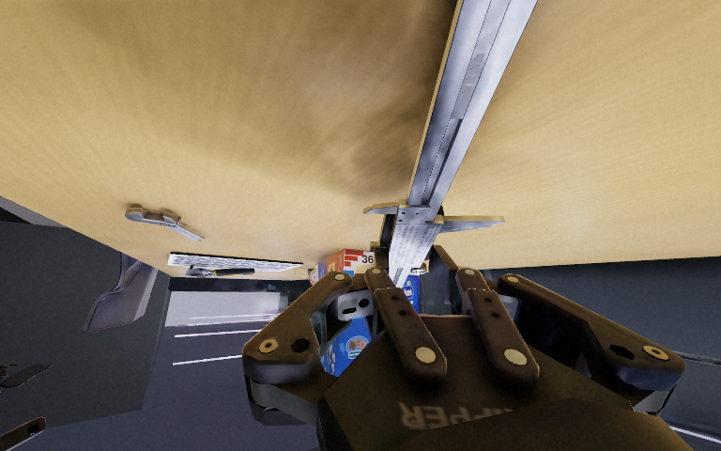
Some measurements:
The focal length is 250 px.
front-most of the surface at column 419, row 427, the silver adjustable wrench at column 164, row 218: the surface at column 419, row 427
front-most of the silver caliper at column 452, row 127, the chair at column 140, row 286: the silver caliper
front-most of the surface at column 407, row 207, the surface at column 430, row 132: the surface at column 430, row 132
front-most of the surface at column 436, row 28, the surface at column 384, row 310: the surface at column 436, row 28
